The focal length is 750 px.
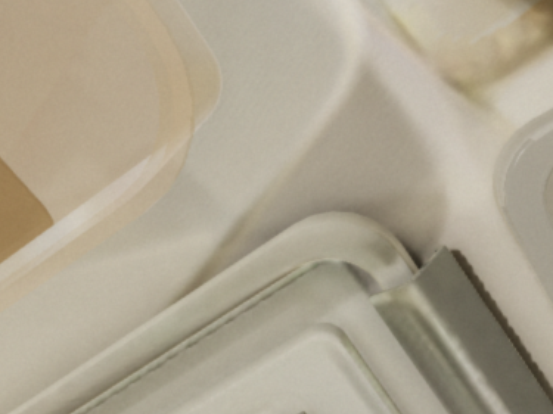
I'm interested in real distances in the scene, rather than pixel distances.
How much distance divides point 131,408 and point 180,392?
2.2cm

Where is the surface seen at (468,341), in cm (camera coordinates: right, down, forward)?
(6.4, 4.5, 24.8)

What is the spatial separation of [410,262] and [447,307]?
0.072 feet

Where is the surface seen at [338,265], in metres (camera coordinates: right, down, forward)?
(0.022, 0.021, 0.269)

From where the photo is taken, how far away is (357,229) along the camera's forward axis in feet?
0.84

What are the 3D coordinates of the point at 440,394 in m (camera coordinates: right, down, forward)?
(0.057, 0.065, 0.258)

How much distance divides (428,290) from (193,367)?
9.7 centimetres

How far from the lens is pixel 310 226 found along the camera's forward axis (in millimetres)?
258

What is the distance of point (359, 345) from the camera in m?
0.27

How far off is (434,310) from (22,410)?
0.547ft

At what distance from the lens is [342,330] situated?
0.27 meters

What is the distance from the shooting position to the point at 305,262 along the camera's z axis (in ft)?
0.86

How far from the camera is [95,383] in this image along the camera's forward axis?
28.2cm

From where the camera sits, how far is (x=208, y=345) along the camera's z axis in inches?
11.10

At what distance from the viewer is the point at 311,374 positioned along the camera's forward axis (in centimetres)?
27.0

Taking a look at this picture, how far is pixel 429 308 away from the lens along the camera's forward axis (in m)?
0.24

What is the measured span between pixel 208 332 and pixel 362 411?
0.211ft

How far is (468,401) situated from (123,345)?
12.7cm
